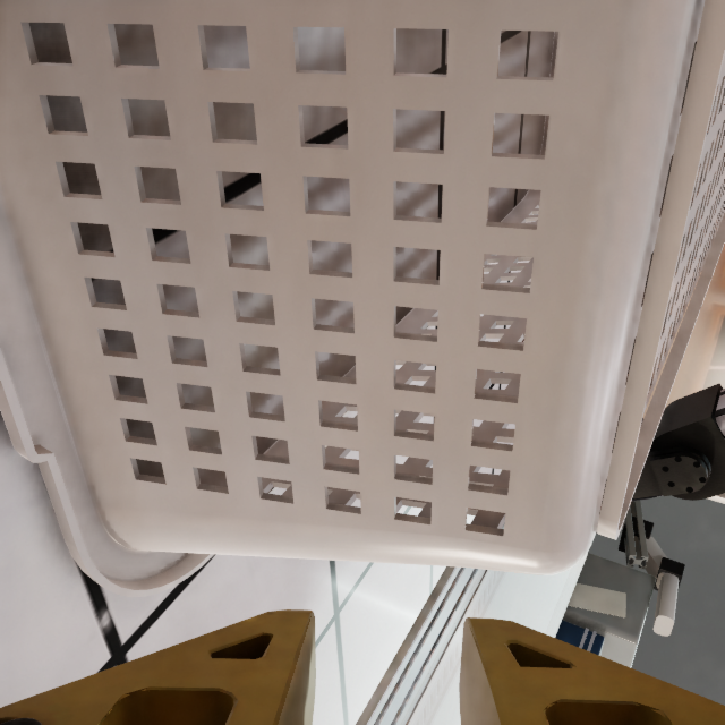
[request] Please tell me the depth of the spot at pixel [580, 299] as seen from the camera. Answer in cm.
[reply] 11.3
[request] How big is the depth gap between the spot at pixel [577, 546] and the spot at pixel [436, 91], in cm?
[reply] 4.1
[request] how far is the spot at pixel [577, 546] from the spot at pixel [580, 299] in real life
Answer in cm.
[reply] 5.4
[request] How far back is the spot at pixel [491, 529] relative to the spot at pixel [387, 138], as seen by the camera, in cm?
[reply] 3.7
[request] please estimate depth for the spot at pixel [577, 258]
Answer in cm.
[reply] 11.0
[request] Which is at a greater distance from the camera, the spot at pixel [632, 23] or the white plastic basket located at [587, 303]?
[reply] white plastic basket located at [587, 303]
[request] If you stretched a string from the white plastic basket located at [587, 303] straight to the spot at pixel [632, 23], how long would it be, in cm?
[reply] 3.9
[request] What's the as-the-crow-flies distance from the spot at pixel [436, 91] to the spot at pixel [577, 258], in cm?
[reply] 3.1
